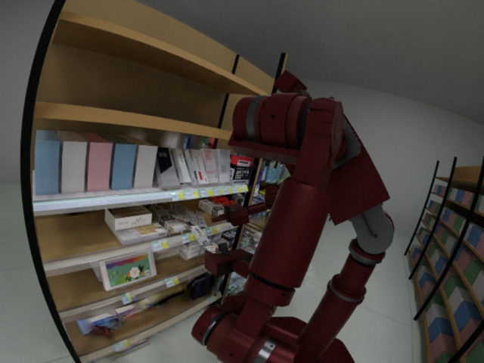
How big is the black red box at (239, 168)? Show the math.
Actual size: about 14.7 cm
Edge pixels: (237, 184), (242, 156)
Size in pixels = sqrt((242 - 237)^2 + (184 - 156)^2) = 28 px
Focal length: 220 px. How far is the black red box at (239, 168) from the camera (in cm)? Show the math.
Depth = focal length * actual size / size in pixels = 220 * 14.7 / 28 = 115.5 cm
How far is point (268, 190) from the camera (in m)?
0.985
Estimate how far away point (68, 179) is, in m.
0.489
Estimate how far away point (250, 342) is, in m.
0.218
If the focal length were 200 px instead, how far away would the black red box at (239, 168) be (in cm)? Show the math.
Depth = focal length * actual size / size in pixels = 200 * 14.7 / 28 = 105.0 cm
